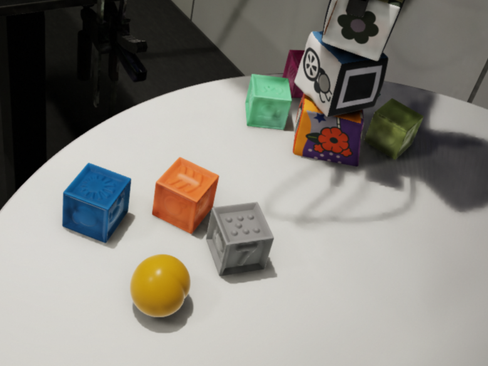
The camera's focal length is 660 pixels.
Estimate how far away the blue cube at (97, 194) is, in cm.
71.7
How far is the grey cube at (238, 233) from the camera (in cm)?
72.8
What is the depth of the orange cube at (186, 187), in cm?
76.3
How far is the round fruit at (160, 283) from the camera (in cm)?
61.9
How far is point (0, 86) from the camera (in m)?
1.14
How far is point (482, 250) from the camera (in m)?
0.82
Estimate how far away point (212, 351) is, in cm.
64.4
